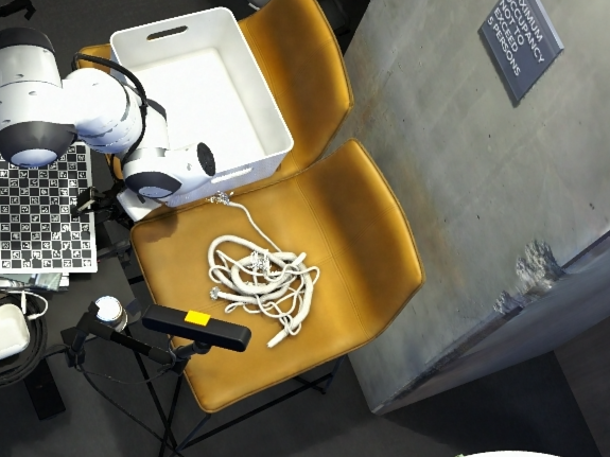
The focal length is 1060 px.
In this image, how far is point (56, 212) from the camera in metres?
2.22

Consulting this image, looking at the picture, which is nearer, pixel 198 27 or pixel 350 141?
pixel 350 141

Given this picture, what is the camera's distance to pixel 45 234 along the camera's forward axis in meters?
2.19

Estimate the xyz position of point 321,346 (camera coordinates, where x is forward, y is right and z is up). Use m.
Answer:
(2.341, 0.037, -0.259)

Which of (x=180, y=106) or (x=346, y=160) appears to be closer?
(x=346, y=160)

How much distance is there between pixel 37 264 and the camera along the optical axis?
85.23 inches

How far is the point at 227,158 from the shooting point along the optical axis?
2.46 metres

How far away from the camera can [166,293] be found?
2.33 metres

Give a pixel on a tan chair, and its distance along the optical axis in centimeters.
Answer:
[354,288], 238.0 centimeters

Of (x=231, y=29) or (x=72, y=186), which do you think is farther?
(x=231, y=29)

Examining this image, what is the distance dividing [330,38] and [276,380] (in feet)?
2.47

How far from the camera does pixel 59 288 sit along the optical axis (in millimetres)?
2195

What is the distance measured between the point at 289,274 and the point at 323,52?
49.5 cm

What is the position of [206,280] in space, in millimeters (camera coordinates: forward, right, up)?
(2359, -218, -115)

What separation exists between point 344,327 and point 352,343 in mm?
41

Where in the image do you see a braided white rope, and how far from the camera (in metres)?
[246, 297], 2.344 metres

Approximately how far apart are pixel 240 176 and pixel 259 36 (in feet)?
1.29

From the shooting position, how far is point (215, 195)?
2.42m

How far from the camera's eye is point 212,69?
8.317 feet
